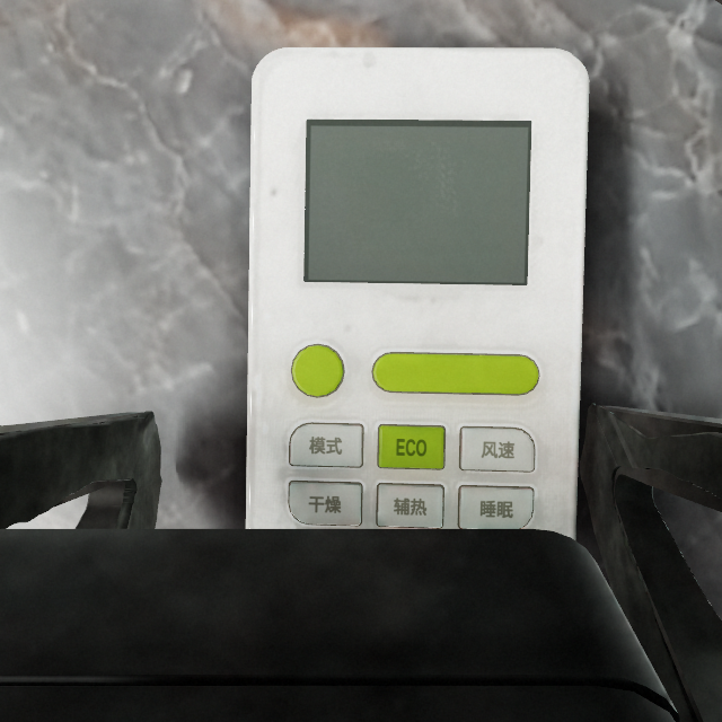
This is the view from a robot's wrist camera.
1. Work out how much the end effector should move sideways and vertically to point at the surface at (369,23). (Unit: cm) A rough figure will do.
Aligning the claw with the surface at (369,23) in the gripper's own frame takes 0 cm left and 7 cm up.
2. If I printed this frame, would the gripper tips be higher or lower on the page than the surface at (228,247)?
In the frame, the gripper tips appear lower than the surface at (228,247).
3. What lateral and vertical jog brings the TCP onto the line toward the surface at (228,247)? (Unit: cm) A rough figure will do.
Depth aside, aligning with the surface at (228,247) needs a move of 3 cm left and 3 cm up.
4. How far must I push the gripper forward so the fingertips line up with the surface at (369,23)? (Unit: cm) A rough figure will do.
Measured along the approach axis, the fingertips are short of the surface at (369,23) by 3 cm.
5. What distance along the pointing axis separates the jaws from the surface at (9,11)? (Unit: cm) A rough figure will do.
Depth-wise, along the approach, the surface at (9,11) lies in front of the fingers by 4 cm.
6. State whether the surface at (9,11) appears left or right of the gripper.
With respect to the fingers, the surface at (9,11) is located on the left.
